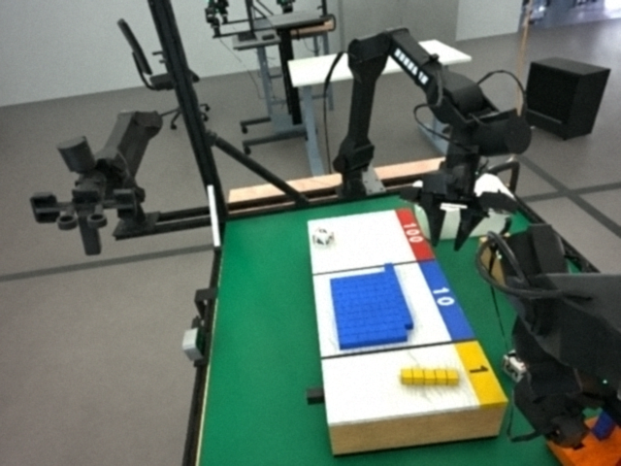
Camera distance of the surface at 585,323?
0.246 meters.

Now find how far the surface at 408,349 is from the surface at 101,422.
1.469 meters.

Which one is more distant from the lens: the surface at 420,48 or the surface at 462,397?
The surface at 420,48.

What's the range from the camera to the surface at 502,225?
0.868 meters.

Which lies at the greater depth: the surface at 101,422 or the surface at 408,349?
The surface at 101,422.

